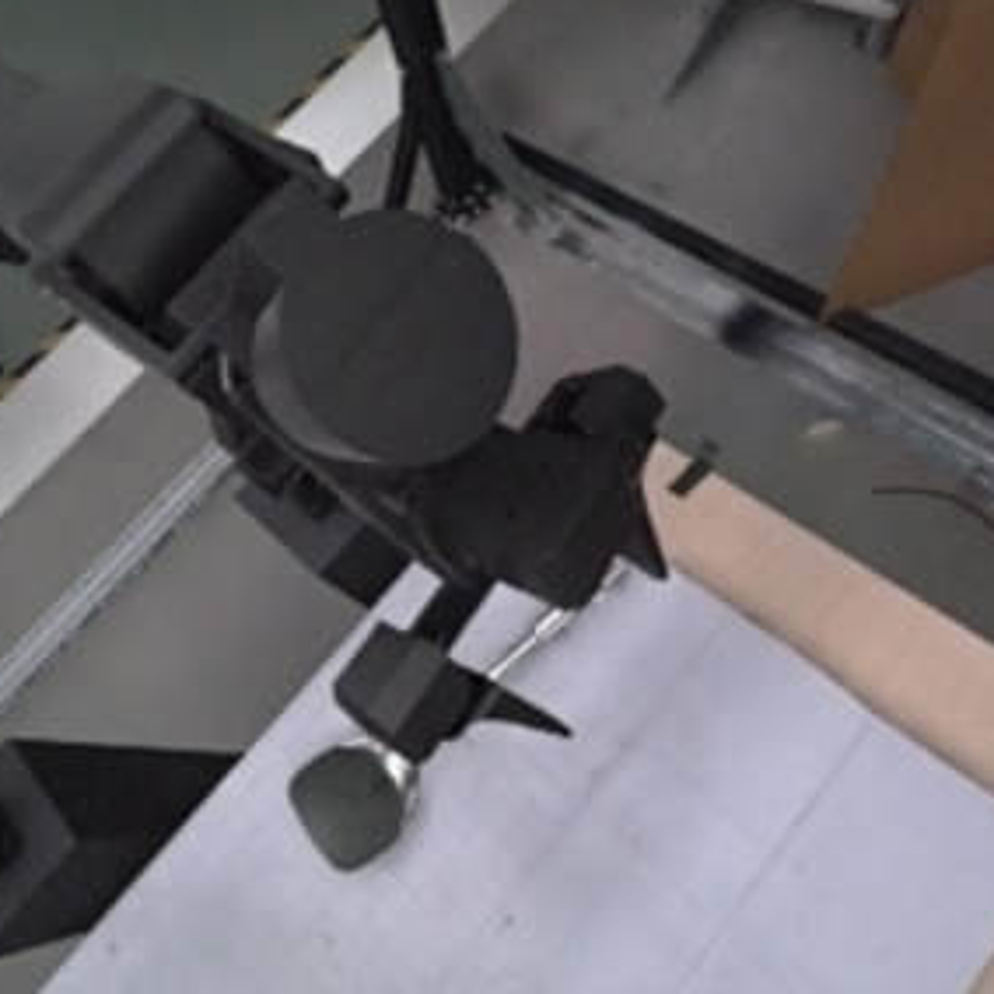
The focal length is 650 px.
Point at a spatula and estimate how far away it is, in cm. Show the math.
Location: (355, 810)
Edges: (315, 756), (398, 839)
Size in pixels = √((398 − 315)² + (839 − 756)²) = 117 px
True size ≈ 9.7 cm
Depth = focal length × true size / size in pixels = 650 × 9.7 / 117 = 53.9 cm
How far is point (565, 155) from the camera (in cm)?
162.7
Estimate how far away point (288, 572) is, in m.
1.399
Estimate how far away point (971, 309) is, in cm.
126.4
